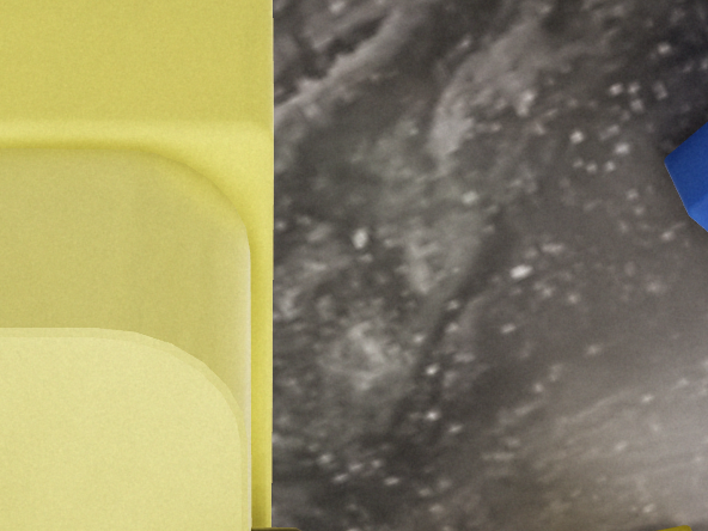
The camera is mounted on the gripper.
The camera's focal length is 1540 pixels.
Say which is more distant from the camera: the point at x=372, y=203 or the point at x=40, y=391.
The point at x=372, y=203 is further.

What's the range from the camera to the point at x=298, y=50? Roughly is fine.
That's 27 cm.

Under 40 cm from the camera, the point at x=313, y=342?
yes

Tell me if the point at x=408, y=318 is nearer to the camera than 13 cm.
no

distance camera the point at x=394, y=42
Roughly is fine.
The camera is 27 cm from the point at x=394, y=42.

